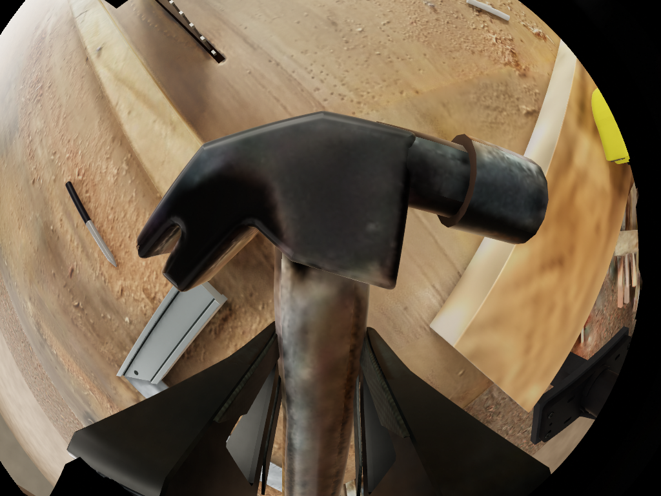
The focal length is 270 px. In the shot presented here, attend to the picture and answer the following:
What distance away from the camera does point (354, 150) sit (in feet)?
0.221

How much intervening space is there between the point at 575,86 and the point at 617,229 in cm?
15.4

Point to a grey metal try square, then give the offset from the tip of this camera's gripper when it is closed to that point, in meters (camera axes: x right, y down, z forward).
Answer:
[151,352], offset (-0.162, 0.062, 0.101)

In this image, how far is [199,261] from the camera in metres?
0.073

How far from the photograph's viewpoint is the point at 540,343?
17.1cm

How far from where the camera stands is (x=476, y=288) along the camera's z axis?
0.608 feet

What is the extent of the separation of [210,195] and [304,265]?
1.32 inches

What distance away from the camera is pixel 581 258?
168mm

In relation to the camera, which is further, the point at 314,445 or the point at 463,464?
the point at 314,445

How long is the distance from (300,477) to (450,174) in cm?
13.3

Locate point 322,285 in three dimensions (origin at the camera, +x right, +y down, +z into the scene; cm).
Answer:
(-0.2, 1.1, 7.7)

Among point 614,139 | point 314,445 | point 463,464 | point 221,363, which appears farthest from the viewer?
point 614,139

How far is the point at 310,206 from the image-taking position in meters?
0.069

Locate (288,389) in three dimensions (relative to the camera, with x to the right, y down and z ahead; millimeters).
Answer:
(-14, 49, 85)

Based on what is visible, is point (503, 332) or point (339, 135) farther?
point (503, 332)

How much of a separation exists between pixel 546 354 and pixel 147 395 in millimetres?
389

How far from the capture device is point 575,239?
0.550 feet

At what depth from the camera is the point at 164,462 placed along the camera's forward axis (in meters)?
0.025
